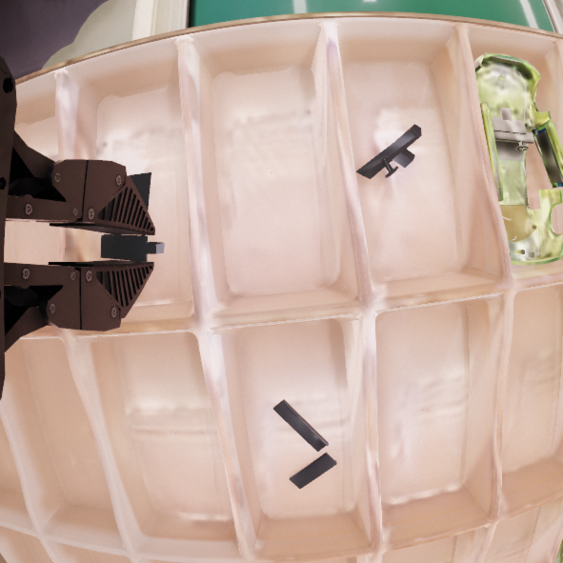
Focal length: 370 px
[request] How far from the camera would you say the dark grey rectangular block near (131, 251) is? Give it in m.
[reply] 0.196 m
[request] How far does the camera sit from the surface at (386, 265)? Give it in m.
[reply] 0.210 m
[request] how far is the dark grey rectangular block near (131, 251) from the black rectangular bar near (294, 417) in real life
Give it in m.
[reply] 0.135 m
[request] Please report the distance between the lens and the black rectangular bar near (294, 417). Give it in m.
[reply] 0.215 m
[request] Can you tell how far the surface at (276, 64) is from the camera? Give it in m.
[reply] 0.201 m
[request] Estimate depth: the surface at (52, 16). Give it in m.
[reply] 0.186 m
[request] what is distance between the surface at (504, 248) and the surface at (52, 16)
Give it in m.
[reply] 0.334 m
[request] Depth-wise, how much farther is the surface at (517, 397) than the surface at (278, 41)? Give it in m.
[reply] 0.035 m
